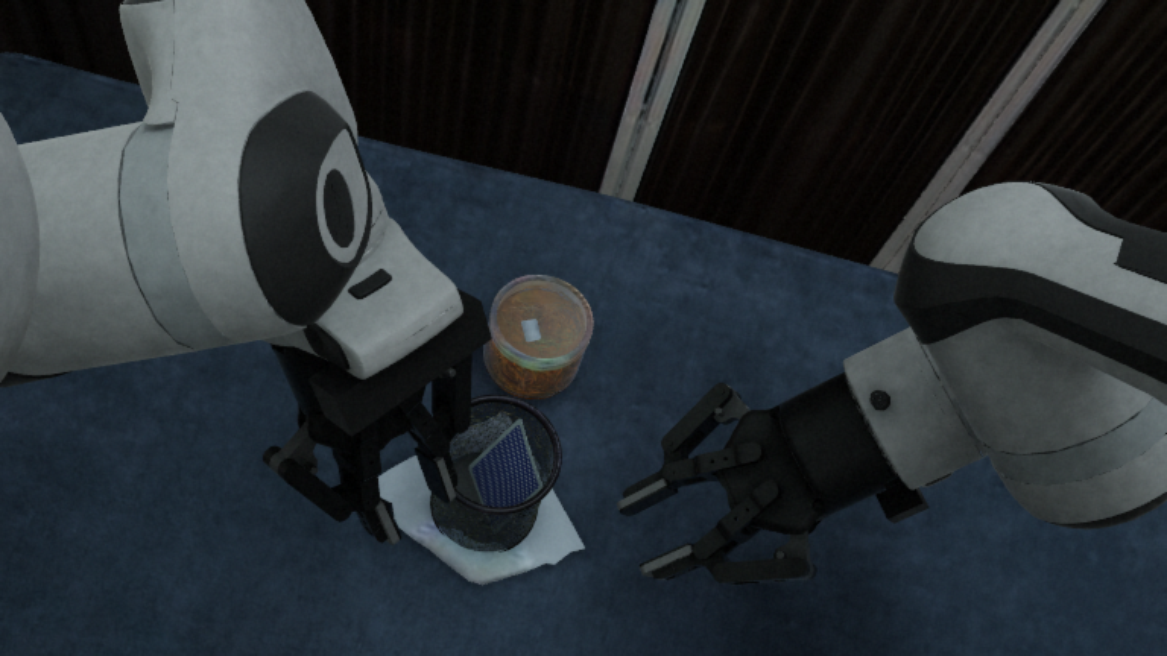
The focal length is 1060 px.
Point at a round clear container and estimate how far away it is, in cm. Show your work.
Location: (552, 384)
Edges: (484, 365), (574, 378)
Size in the image = √((574 − 484)² + (378 − 365)²) = 91 px
Actual size ≈ 7.3 cm
Distance from the camera = focal length × actual size / size in the image = 1060 × 7.3 / 91 = 85.0 cm
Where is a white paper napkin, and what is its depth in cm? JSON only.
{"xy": [550, 539], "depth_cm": 80.4}
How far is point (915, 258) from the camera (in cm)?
51.1
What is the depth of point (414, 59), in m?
1.262
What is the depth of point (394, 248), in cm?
53.1
